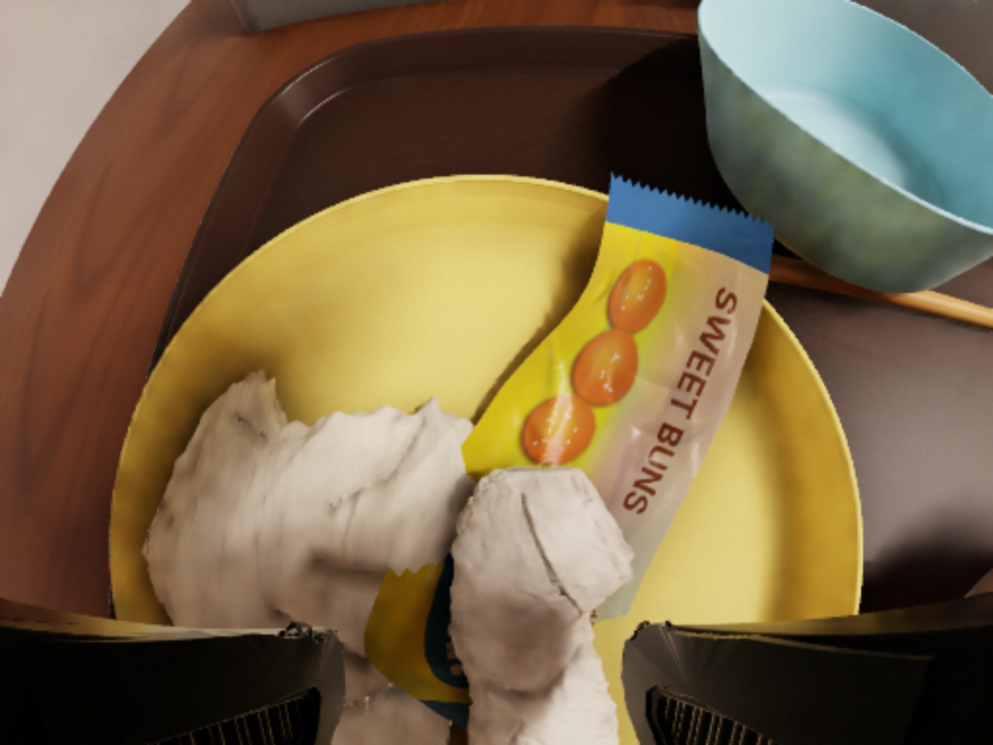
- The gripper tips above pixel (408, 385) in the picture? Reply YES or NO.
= NO
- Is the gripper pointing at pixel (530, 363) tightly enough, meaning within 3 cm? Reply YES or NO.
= NO
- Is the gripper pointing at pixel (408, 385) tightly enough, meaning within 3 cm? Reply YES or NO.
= NO
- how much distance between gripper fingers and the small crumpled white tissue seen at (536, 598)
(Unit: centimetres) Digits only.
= 2.1
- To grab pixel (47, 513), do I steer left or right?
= left
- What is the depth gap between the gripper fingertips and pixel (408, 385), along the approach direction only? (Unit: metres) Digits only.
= 0.052
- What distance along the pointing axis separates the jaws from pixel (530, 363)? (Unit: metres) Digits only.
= 0.040
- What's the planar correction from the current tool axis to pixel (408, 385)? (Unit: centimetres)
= left: 2.2 / up: 4.9
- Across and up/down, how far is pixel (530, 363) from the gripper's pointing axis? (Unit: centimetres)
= right: 0.8 / up: 5.4
